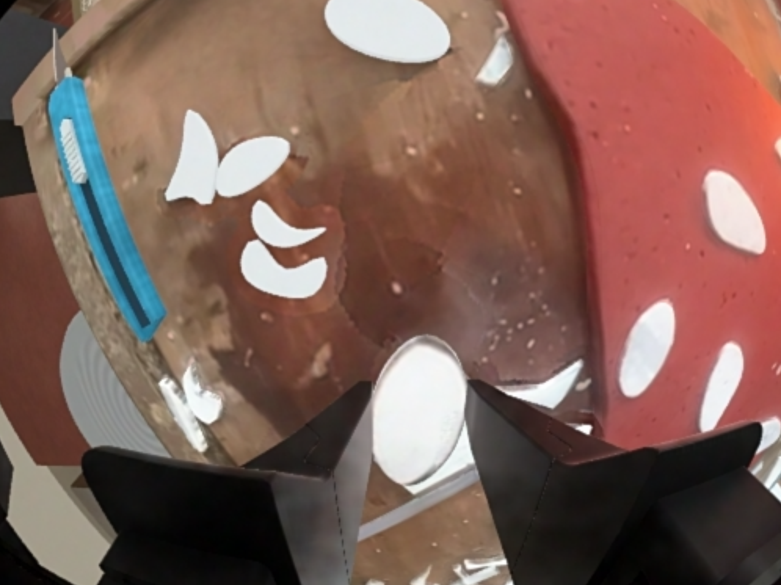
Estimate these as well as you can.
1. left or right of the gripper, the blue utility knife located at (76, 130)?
left
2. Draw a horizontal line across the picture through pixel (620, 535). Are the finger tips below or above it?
above
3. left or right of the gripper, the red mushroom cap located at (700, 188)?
right
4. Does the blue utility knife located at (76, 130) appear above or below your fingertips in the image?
above
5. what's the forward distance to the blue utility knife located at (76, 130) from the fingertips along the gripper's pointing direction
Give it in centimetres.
3.5
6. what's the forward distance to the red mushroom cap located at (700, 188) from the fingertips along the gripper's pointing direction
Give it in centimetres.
2.5
